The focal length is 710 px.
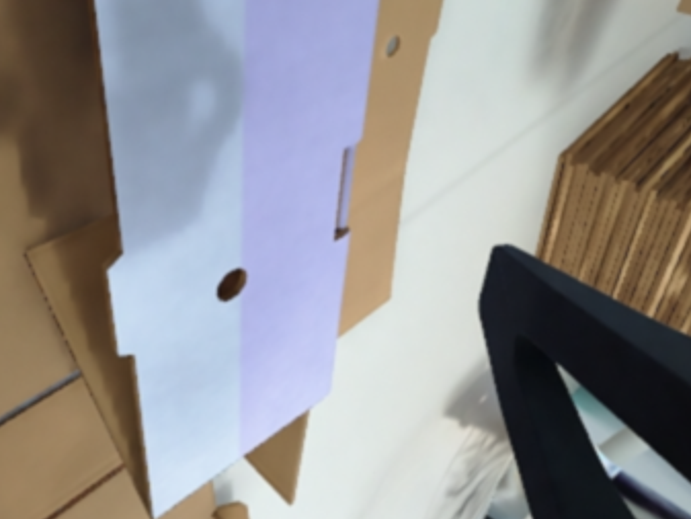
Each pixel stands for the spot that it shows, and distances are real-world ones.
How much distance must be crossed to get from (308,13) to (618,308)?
0.117 m

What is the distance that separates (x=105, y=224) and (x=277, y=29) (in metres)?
0.124

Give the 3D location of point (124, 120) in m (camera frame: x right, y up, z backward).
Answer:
(-0.050, 0.031, -0.151)

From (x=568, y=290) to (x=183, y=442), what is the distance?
0.172 m

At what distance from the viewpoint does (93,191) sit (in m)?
0.258

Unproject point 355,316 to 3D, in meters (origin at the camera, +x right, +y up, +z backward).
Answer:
(0.005, -0.039, -0.495)

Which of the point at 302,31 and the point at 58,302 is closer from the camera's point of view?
the point at 302,31

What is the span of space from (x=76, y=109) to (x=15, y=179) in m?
0.033

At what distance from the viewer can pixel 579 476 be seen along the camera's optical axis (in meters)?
0.106

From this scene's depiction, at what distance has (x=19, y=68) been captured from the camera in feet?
0.686

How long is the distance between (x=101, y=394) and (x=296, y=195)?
10.5cm

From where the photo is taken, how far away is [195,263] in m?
0.196

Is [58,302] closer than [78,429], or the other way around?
[58,302]

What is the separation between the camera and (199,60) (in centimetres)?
15.9

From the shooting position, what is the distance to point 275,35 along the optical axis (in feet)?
0.571

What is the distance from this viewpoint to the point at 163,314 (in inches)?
7.73

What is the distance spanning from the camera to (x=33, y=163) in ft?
0.756

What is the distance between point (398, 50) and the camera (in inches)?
15.15

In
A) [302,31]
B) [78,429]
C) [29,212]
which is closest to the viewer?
[302,31]

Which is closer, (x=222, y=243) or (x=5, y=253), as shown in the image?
(x=222, y=243)

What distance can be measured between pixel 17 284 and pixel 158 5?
150 mm

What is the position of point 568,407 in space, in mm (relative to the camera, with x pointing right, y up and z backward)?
(31, -21, -111)

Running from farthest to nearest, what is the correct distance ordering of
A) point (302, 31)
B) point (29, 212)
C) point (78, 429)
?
point (78, 429) → point (29, 212) → point (302, 31)
